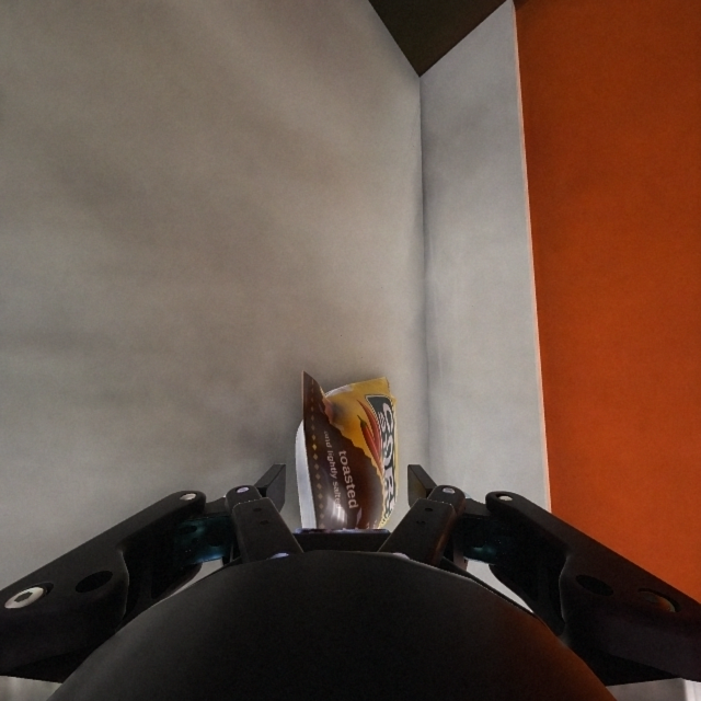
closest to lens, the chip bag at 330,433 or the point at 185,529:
the point at 185,529
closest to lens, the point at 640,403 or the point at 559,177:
the point at 640,403
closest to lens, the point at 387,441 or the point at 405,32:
the point at 387,441
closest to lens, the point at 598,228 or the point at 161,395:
the point at 161,395
